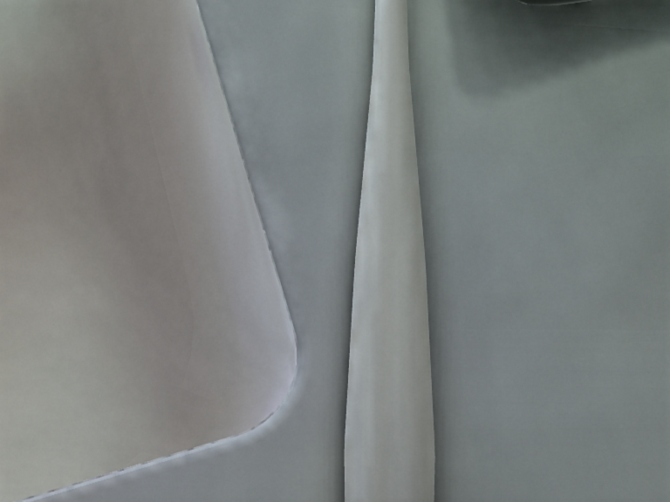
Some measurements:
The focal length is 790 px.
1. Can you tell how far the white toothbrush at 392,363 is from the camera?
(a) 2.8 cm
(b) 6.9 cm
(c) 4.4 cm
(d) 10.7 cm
d
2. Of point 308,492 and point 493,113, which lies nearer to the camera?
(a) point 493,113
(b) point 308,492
b
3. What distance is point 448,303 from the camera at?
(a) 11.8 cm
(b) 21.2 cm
a
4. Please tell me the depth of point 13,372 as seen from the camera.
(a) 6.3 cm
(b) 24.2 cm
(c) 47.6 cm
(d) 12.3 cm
b
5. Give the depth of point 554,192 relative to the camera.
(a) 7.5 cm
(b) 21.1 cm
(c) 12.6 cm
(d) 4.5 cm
c
